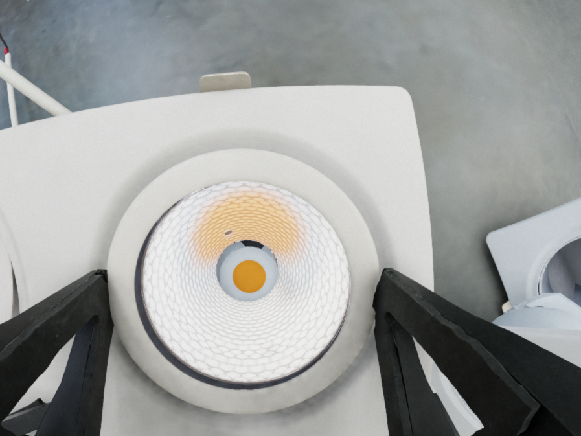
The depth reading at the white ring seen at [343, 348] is 96 millimeters.
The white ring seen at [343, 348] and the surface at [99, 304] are 75 millimeters apart.
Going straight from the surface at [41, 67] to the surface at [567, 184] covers 475 millimeters.
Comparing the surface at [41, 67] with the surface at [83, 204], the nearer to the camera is the surface at [83, 204].
